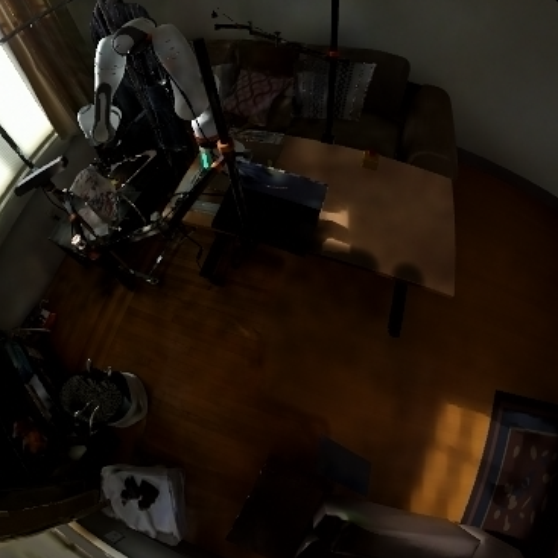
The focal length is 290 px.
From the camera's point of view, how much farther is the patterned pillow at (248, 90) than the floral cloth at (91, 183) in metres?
0.51
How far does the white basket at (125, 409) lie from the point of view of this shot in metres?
1.15
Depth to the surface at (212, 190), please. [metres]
1.19
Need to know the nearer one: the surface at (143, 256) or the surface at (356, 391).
surface at (356, 391)
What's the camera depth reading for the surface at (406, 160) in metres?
1.41
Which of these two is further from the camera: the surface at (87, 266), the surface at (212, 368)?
surface at (87, 266)
